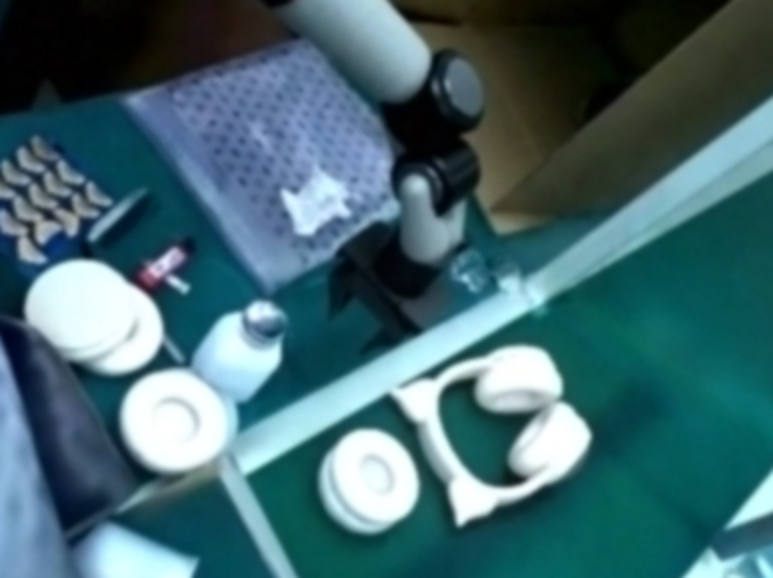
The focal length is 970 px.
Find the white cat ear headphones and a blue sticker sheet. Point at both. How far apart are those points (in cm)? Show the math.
White cat ear headphones: at (569, 436), depth ≈ 103.5 cm
Blue sticker sheet: at (29, 195), depth ≈ 90.5 cm
Offset in the image plane ≈ 58.8 cm
Depth offset = 103.5 − 90.5 = 13.0 cm
Total distance = √(offset in the image plane² + depth offset²) = √(58.8² + 13.0²) = 60.2 cm
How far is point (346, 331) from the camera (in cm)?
104.6
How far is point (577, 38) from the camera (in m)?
1.620
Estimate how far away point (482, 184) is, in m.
1.279
